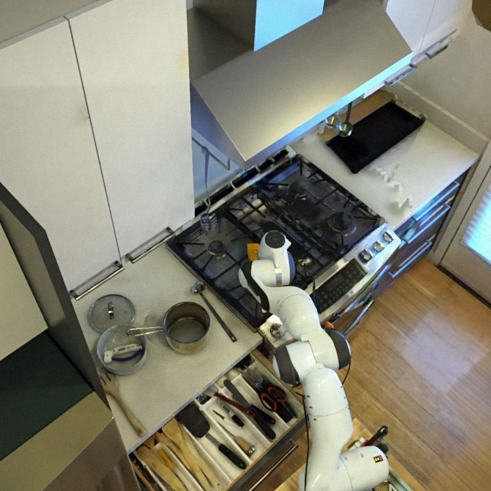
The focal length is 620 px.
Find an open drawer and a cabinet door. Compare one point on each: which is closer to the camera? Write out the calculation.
Open drawer: pixel (287, 439), depth ≈ 215.9 cm
Cabinet door: pixel (151, 197), depth ≈ 178.1 cm
Depths: 178.1 < 215.9
Answer: cabinet door
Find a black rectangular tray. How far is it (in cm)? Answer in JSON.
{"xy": [393, 120], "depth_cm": 304.3}
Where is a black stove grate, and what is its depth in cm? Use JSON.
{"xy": [240, 195], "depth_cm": 267.0}
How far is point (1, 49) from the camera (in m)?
1.144
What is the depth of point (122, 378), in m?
2.219
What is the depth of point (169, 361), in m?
2.264
